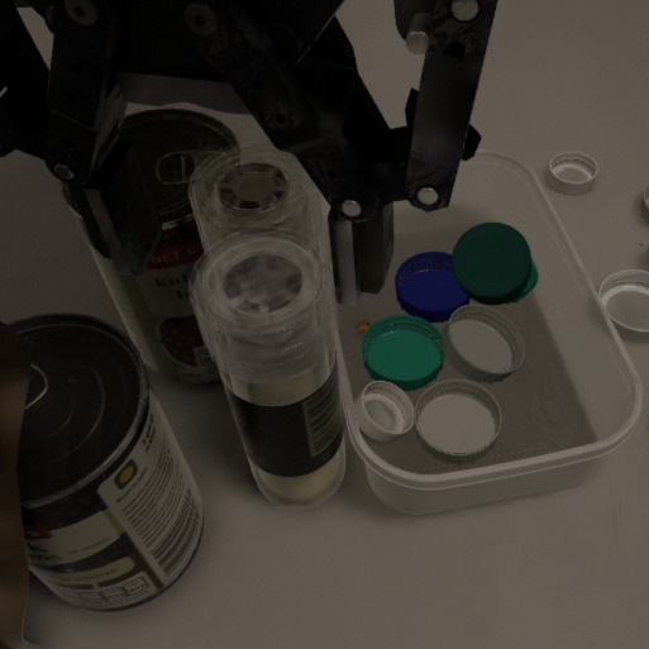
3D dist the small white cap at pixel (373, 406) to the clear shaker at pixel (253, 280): 13.2 cm
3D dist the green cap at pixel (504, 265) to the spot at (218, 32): 24.6 cm
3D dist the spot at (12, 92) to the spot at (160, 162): 11.8 cm
